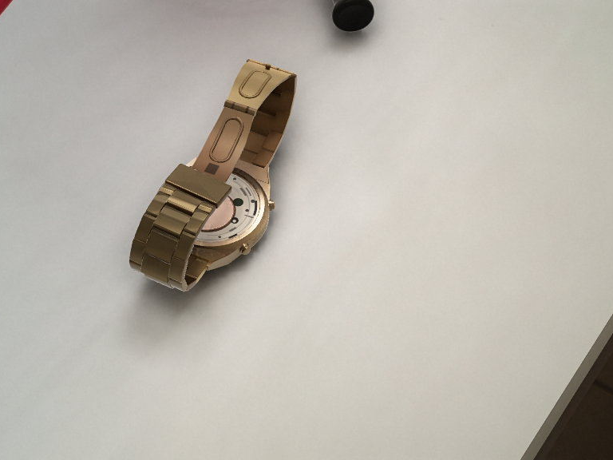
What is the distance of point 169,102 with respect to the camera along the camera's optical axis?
628 mm

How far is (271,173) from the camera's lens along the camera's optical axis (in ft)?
1.988

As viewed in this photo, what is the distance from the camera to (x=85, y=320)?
0.560 m

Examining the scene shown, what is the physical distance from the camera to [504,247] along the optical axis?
23.10 inches

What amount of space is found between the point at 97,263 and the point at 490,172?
159 mm

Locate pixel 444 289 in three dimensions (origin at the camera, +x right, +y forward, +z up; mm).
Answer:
(52, 573, -22)

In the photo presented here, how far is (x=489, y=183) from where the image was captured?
60.6cm

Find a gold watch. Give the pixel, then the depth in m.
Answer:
[183,237], 0.537 m

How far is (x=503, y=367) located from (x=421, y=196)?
8.4 centimetres

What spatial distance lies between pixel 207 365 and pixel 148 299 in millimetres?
36

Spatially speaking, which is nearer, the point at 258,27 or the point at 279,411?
the point at 279,411

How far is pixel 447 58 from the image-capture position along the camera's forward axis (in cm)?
64.8

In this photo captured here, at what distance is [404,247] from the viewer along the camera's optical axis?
0.585 metres

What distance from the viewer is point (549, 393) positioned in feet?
1.793

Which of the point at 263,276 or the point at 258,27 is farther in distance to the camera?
the point at 258,27

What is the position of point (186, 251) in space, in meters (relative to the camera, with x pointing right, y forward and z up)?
(-0.042, 0.536, -0.007)

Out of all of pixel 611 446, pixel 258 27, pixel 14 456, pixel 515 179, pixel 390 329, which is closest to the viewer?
pixel 14 456

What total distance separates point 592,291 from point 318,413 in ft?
0.385
